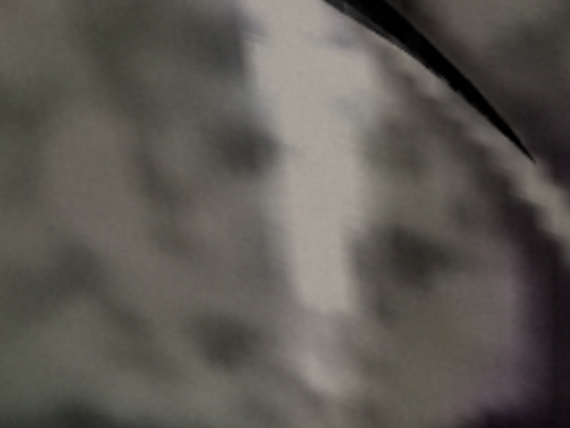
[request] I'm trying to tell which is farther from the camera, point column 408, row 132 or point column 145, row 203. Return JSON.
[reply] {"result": "point column 145, row 203"}
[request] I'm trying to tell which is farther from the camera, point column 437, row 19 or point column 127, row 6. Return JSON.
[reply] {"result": "point column 127, row 6"}
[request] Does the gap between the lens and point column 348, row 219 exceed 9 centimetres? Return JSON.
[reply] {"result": true}
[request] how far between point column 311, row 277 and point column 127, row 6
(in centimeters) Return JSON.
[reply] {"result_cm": 3.4}
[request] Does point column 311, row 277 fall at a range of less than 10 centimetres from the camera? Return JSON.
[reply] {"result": false}
